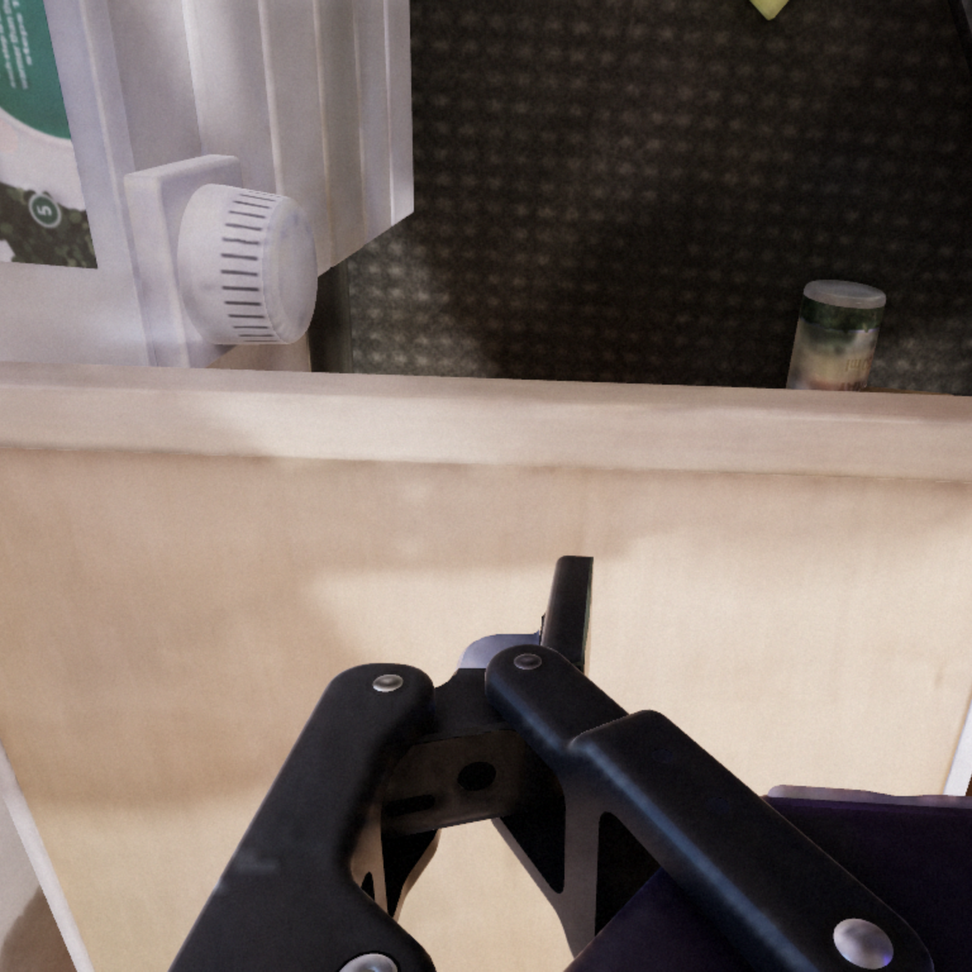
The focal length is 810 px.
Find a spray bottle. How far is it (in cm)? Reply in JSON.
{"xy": [843, 319], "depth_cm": 83.6}
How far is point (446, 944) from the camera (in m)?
0.34
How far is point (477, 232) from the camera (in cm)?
88.9
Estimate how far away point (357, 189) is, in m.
0.55
